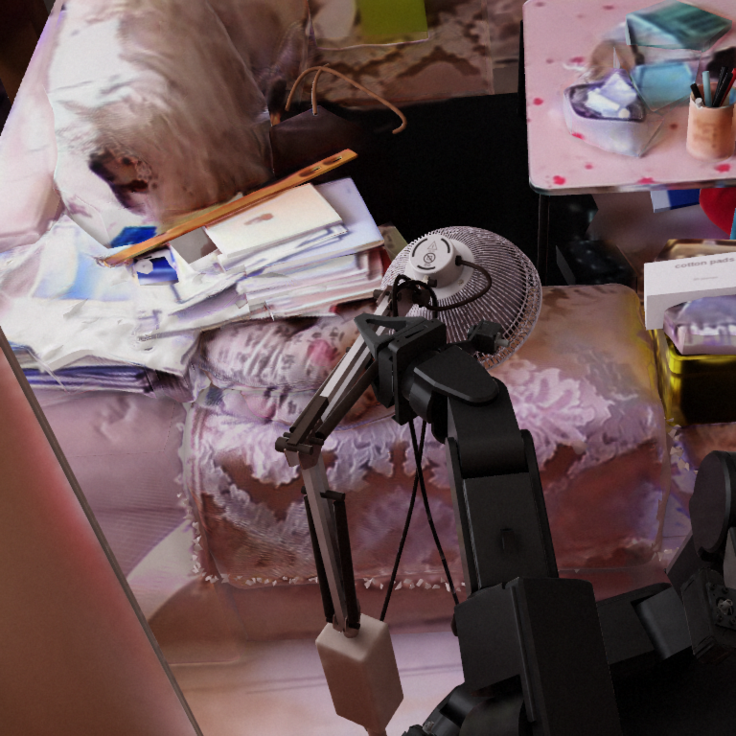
Operator: What distance is the small blue packet at pixel 168,273 from the camera at (m)? No need to be exact. Reply in plain English.
Robot: Relative to the camera, the small blue packet at pixel 168,273 sits at a depth of 1.7 m.
Operator: How far into the scene is the purple white container at pixel 617,121, counting from the camera (m)? No need to be exact. Reply in plain English.
Robot: The depth of the purple white container at pixel 617,121 is 1.8 m.
Operator: Compute the depth of the cream booklet at pixel 270,222 in camera coordinates. (Unit: m) No need to be exact. Reply in plain English.
Robot: In camera coordinates, the cream booklet at pixel 270,222 has a depth of 1.7 m.
